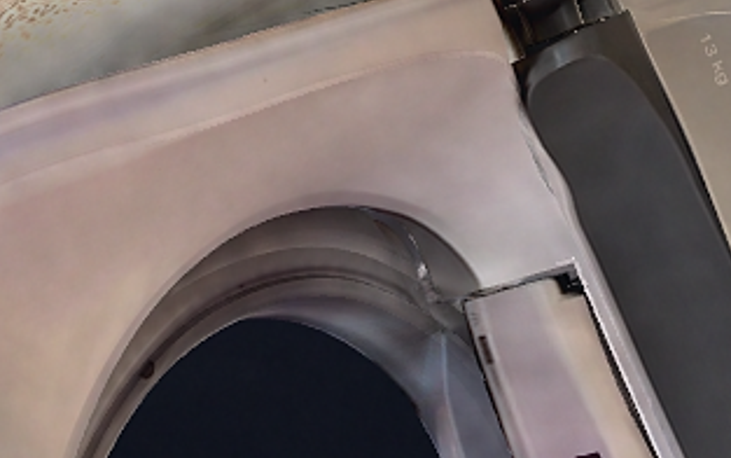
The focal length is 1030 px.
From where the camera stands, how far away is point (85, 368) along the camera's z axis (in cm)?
41.1

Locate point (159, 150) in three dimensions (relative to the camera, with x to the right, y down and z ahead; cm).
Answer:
(-7.6, -2.9, 37.5)

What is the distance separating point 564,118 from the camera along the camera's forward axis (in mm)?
547

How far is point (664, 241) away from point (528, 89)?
0.115m

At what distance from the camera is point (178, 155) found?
384 mm

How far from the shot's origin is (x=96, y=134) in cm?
35.7

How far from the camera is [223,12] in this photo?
2.356 feet

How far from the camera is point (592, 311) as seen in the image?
603 millimetres

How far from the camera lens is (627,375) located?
594 mm

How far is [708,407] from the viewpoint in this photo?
58.8 centimetres

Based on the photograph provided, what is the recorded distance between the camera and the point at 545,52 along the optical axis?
1.703ft

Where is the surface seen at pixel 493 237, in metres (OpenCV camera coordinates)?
(0.072, 0.004, 0.608)

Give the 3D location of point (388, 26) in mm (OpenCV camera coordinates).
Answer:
(10, -92, 463)
